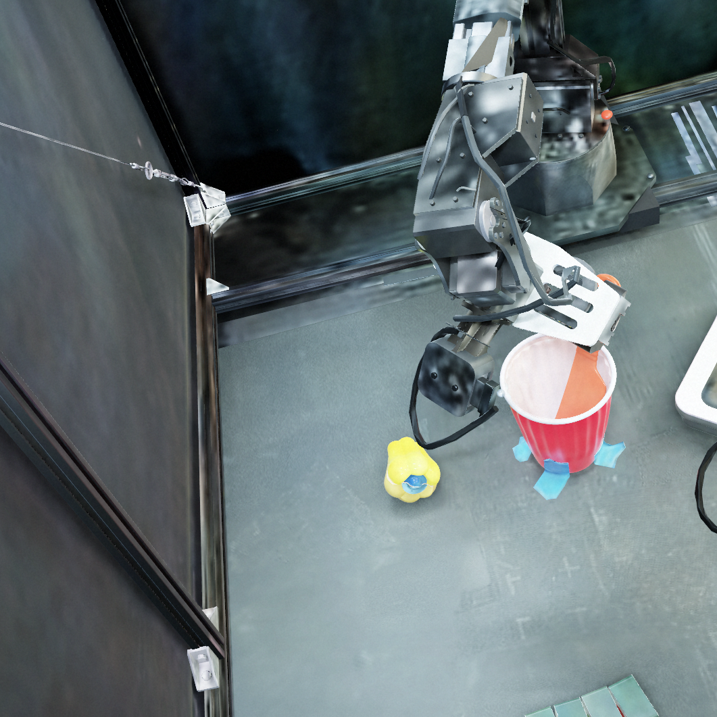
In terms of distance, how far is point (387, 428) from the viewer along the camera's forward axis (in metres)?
1.00

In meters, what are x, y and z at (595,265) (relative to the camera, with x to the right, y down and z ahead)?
(0.260, -0.101, 1.077)

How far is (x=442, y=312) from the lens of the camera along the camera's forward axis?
1.08 metres

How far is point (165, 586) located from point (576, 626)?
34.5 centimetres

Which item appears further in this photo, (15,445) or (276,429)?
(276,429)

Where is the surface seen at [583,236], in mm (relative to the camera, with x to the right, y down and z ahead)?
(241, -131, 1053)

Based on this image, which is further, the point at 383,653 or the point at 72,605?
the point at 383,653

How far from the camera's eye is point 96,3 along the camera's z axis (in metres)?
1.02

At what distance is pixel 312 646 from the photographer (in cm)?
87.0

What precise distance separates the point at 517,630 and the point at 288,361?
39.9 centimetres

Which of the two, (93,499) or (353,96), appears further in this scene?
(353,96)

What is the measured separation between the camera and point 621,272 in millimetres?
1063

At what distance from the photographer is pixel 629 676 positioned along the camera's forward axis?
759 millimetres

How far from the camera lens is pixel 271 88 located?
3.809ft

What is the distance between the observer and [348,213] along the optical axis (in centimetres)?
121.9

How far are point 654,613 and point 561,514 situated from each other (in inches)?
4.77

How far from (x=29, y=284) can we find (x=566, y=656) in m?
0.52
